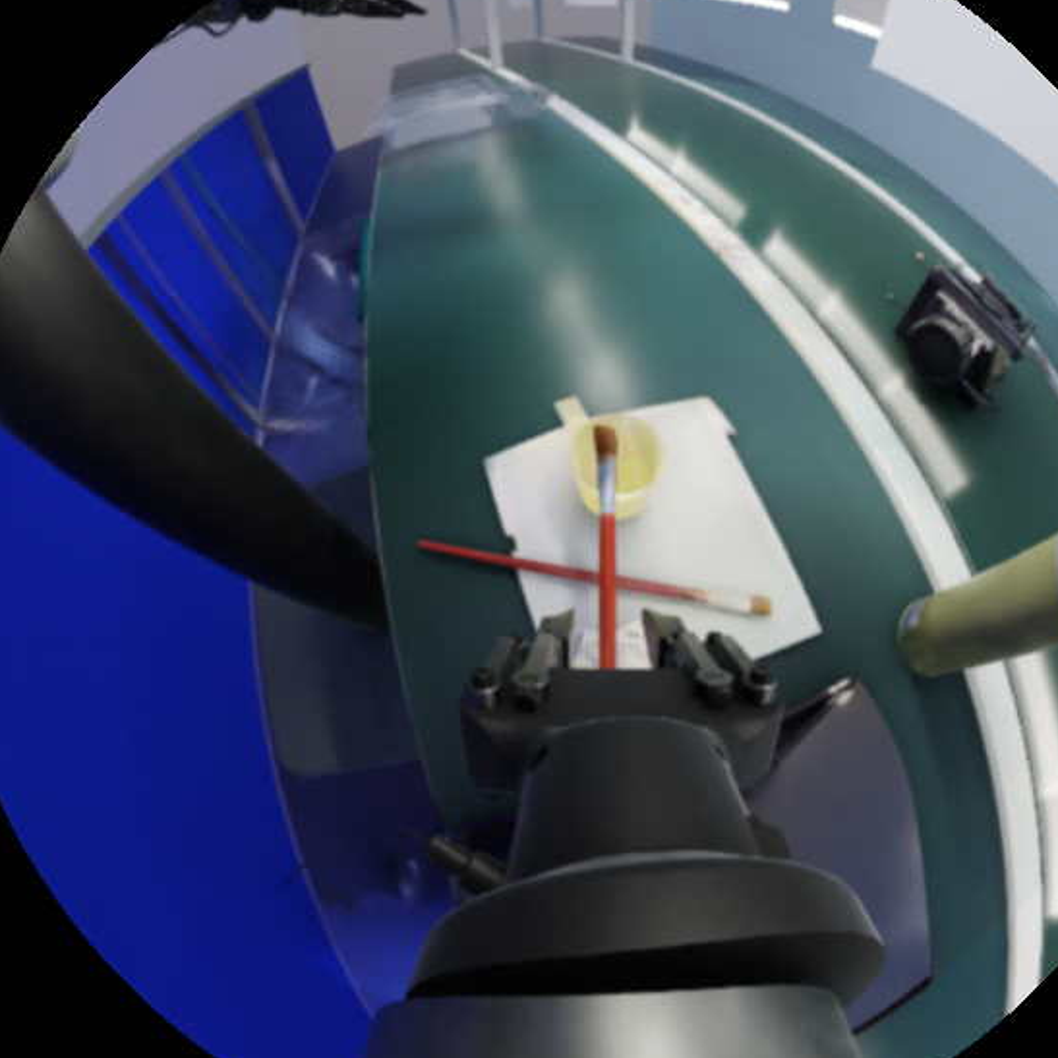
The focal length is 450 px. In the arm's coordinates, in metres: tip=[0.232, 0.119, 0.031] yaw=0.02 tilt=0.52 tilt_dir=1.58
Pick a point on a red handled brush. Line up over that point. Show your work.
Red handled brush: pixel (610, 596)
Spot straight below the gripper: (607, 618)
Gap right in the image: about 0.001 m
Gap up in the image: about 0.013 m
Image right, in the arm's axes = (cos(yaw), sin(yaw)) = (cos(0.02), sin(0.02)) = (1.000, 0.020)
Image up, in the arm's axes = (-sin(yaw), cos(yaw)) = (-0.020, 1.000)
Move = gap right * image right + gap up * image up = 0.001 * (1.000, 0.020) + 0.013 * (-0.020, 1.000) = (0.001, 0.013) m
Goal = tip + move = (0.232, 0.119) + (0.001, 0.013) = (0.233, 0.132) m
Distance to move = sqrt(0.001^2 + 0.013^2) = 0.013 m
Already lined up (within 0.02 m)? 0.013 < 0.02, so yes
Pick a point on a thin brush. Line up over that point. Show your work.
Thin brush: pixel (712, 596)
Spot straight below the gripper: (607, 618)
Gap right in the image: about 0.071 m
Gap up in the image: about 0.022 m
Image right, in the arm's axes = (cos(yaw), sin(yaw)) = (cos(0.02), sin(0.02)) = (1.000, 0.020)
Image up, in the arm's axes = (-sin(yaw), cos(yaw)) = (-0.020, 1.000)
Move = gap right * image right + gap up * image up = 0.071 * (1.000, 0.020) + 0.022 * (-0.020, 1.000) = (0.071, 0.023) m
Goal = tip + move = (0.232, 0.119) + (0.071, 0.023) = (0.303, 0.142) m
Distance to move = sqrt(0.071^2 + 0.023^2) = 0.075 m
Already lined up (within 0.02 m)? 0.075 >= 0.02, so no
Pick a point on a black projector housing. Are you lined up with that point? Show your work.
Black projector housing: pixel (946, 349)
Spot straight below the gripper: (607, 618)
Gap right in the image: about 0.328 m
Gap up in the image: about 0.226 m
Image right, in the arm's axes = (cos(yaw), sin(yaw)) = (cos(0.02), sin(0.02)) = (1.000, 0.020)
Image up, in the arm's axes = (-sin(yaw), cos(yaw)) = (-0.020, 1.000)
Move = gap right * image right + gap up * image up = 0.328 * (1.000, 0.020) + 0.226 * (-0.020, 1.000) = (0.323, 0.233) m
Goal = tip + move = (0.232, 0.119) + (0.323, 0.233) = (0.555, 0.352) m
Distance to move = sqrt(0.323^2 + 0.233^2) = 0.398 m
Lined up (within 0.02 m)? 0.398 >= 0.02, so no
